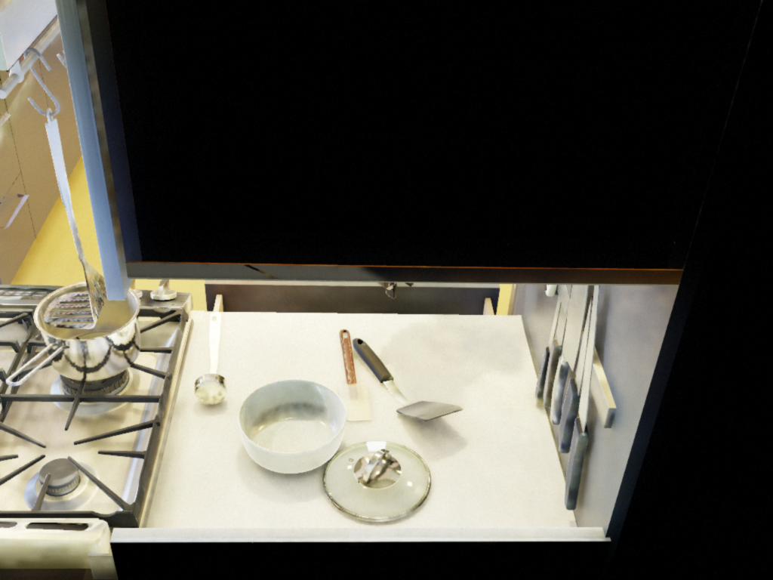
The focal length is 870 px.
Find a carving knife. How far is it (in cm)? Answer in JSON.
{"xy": [574, 393], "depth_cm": 131.1}
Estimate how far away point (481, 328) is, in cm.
174.4
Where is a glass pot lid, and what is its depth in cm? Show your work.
Pixel: (352, 485)
Edges: (322, 481), (431, 481)
Size in the image = 431 − 322 = 109 px
Real size ≈ 17.4 cm
Depth = focal length × real size ÷ size in the image = 870 × 17.4 ÷ 109 = 138.9 cm
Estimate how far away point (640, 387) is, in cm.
107.1
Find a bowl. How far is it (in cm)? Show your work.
Pixel: (300, 438)
Edges: (238, 426), (345, 426)
Size in the image = 345 − 238 = 107 px
Real size ≈ 17.8 cm
Depth = focal length × real size ÷ size in the image = 870 × 17.8 ÷ 107 = 144.7 cm
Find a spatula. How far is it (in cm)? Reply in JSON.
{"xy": [424, 411], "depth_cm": 147.6}
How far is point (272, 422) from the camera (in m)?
1.495
